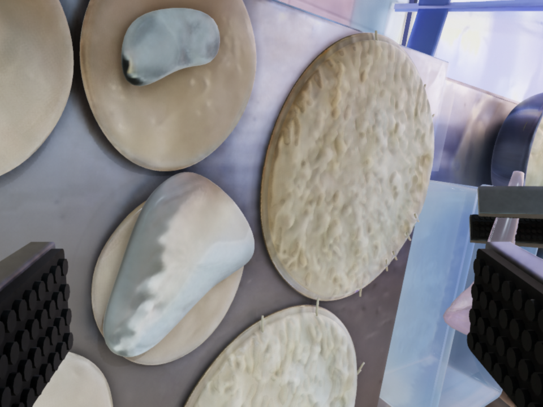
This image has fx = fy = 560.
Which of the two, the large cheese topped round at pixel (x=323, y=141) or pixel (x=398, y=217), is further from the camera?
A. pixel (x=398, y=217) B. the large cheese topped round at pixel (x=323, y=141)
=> A. pixel (x=398, y=217)
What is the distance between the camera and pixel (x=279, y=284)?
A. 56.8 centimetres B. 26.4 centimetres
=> A. 56.8 centimetres
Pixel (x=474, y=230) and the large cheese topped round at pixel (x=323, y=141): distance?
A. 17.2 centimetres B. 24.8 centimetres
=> A. 17.2 centimetres
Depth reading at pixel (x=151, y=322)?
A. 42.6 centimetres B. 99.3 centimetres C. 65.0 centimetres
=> A. 42.6 centimetres
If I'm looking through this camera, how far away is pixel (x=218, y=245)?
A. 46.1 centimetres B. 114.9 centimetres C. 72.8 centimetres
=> A. 46.1 centimetres
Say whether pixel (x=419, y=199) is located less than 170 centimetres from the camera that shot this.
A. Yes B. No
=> A. Yes
